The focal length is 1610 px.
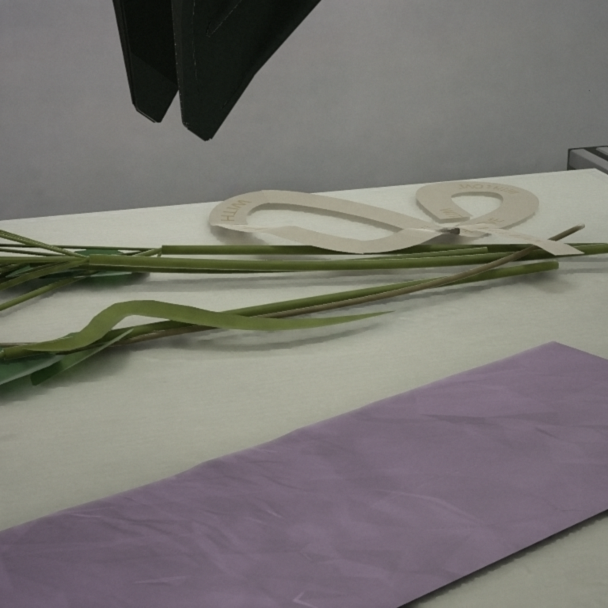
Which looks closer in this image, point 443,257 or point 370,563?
point 370,563

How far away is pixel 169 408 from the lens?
666 mm

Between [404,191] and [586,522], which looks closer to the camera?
[586,522]

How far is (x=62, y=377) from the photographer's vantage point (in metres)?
0.697

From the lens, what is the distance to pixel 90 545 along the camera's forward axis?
53.6cm

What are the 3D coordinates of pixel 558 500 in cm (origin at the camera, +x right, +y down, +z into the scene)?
(9.1, 7.0, 57.6)

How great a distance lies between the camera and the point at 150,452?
62.6cm

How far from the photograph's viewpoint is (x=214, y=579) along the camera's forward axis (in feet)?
1.695

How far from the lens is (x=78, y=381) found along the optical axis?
0.693 metres

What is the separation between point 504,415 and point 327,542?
0.124m

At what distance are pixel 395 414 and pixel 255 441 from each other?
5.6 cm

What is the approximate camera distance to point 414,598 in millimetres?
517

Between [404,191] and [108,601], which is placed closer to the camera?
[108,601]

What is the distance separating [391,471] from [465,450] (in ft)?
0.116

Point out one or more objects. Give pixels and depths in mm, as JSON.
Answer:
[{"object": "cream ribbon", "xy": [414, 228], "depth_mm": 892}, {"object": "flower spray", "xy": [102, 321], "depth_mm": 717}]

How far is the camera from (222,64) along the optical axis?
531mm

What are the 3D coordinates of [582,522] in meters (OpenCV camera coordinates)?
(0.099, 0.078, 0.574)

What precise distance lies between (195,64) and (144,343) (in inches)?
9.26
